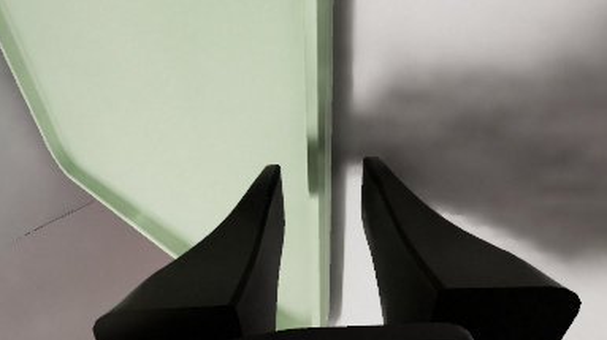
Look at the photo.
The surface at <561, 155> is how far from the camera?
About 0.085 metres
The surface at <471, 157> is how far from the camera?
About 0.100 metres
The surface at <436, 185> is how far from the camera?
About 0.112 metres
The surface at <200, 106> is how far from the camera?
About 0.176 metres
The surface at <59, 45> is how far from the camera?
About 0.261 metres
